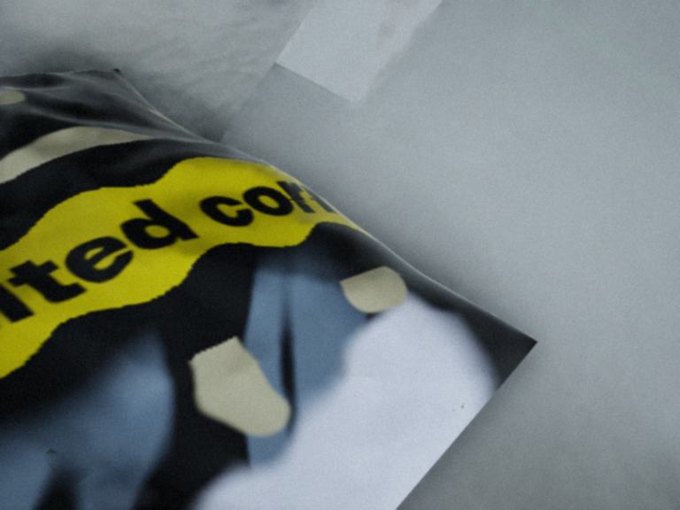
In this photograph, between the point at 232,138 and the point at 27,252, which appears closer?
the point at 27,252

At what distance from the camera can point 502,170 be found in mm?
175

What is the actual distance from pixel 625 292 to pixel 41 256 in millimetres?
144

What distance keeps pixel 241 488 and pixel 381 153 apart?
0.119m

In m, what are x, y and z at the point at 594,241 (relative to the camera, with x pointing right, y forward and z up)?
(0.074, 0.162, 0.004)

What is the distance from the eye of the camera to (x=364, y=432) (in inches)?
4.02

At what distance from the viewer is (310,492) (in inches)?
3.67

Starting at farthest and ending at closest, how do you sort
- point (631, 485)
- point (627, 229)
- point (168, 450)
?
1. point (627, 229)
2. point (631, 485)
3. point (168, 450)

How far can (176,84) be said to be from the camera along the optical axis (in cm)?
19.6

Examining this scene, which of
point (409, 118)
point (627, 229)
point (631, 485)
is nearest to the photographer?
point (631, 485)

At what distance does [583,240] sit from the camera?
0.163 metres

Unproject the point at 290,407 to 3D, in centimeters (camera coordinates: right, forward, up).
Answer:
(-0.9, 9.8, -2.7)

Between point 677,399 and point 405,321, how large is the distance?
8.0 cm

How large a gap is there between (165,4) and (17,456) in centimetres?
18.3

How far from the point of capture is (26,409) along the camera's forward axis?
8.6 centimetres

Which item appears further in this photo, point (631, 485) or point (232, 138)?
point (232, 138)

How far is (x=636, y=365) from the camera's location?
145 mm

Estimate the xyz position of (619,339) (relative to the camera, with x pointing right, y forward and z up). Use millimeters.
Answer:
(74, 149, -22)

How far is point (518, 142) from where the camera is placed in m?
0.180

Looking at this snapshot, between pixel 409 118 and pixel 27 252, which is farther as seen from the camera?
pixel 409 118

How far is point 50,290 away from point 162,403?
2.8 centimetres

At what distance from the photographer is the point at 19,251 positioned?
0.104m
